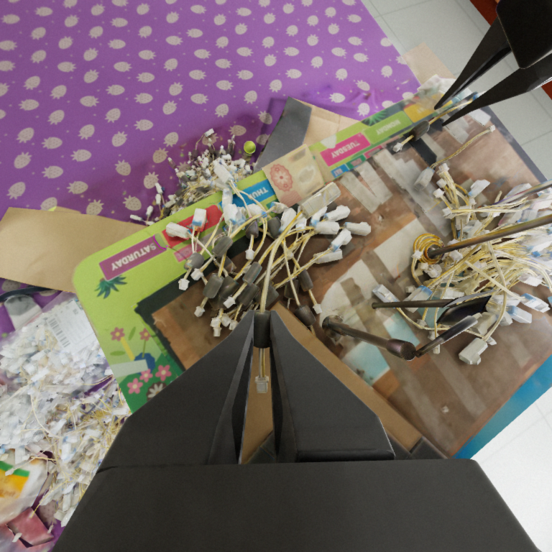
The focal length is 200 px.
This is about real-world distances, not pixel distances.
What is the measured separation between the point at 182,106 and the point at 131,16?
0.367 meters

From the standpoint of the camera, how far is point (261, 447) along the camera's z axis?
16.8 centimetres

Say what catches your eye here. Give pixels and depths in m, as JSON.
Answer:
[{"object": "white wire connector", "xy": [532, 205], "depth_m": 0.214}]

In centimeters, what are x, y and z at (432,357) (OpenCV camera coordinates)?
(16.0, 8.3, 20.2)

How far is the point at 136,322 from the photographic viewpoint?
207 millimetres

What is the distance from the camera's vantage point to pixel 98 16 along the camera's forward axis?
23.48 inches

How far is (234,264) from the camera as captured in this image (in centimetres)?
19.4

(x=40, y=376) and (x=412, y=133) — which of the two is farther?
(x=40, y=376)

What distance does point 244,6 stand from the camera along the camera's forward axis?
641 millimetres

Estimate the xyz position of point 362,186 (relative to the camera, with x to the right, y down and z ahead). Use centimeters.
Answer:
(9.6, -9.9, 21.9)

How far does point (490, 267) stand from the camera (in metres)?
0.204

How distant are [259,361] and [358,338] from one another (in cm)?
7.2

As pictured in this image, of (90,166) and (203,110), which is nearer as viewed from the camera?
(90,166)

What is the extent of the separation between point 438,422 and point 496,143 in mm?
334

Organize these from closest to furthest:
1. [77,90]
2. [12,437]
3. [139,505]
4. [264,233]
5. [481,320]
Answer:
[139,505], [264,233], [481,320], [12,437], [77,90]

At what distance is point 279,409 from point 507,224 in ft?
1.034

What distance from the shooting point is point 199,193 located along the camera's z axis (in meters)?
0.468

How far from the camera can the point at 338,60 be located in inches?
24.60
